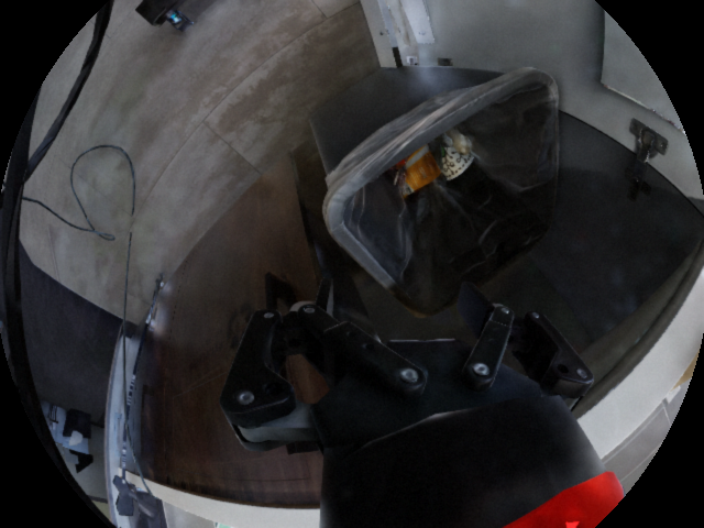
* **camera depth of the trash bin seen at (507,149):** 0.353m
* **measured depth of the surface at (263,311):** 0.107m
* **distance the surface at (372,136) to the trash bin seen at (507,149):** 0.272m
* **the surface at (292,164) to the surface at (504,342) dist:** 0.585m
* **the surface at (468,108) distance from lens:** 0.212m
